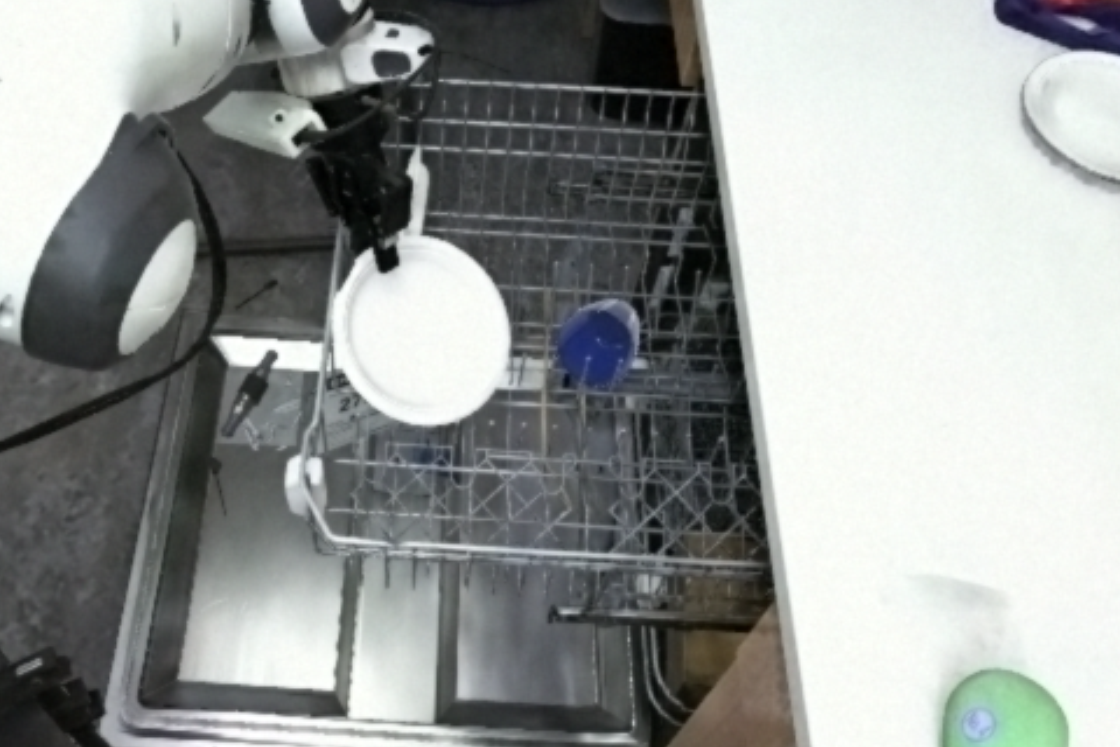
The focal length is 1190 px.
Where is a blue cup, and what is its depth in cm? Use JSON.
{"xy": [603, 337], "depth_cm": 121.7}
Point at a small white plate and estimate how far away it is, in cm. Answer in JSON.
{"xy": [1104, 136], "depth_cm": 103.6}
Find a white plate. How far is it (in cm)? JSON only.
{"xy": [393, 323], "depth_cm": 109.2}
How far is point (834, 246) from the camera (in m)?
0.956
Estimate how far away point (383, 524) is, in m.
1.479
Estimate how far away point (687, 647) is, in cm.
128.1
